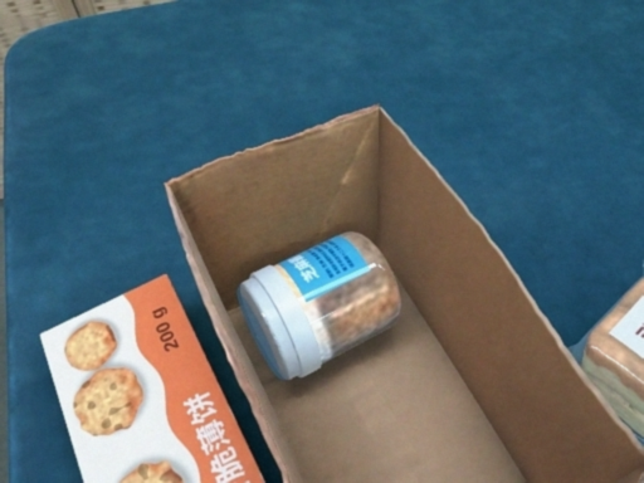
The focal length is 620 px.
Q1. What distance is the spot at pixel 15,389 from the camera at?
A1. ~16.9 inches

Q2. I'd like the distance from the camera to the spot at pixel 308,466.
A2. ~15.4 inches

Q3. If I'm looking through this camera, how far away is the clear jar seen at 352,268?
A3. ~15.3 inches

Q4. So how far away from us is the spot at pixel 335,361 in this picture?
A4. ~17.0 inches

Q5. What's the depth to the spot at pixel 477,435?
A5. ~15.7 inches

